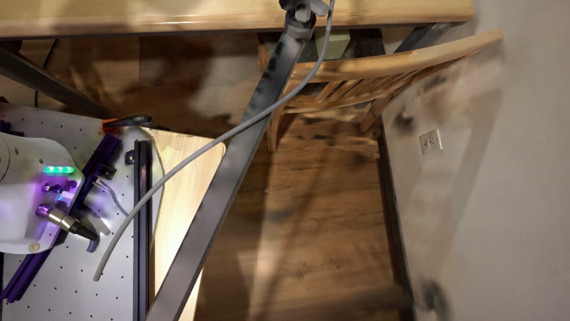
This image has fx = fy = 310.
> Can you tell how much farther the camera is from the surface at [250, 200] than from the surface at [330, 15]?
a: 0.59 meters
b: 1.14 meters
b
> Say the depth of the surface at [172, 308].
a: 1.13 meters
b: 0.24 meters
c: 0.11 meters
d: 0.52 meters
b
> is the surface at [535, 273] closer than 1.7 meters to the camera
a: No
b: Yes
b
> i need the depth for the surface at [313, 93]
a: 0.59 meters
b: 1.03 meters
b
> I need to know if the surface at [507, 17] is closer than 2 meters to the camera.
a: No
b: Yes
b
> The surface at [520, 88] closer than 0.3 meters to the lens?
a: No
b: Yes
a
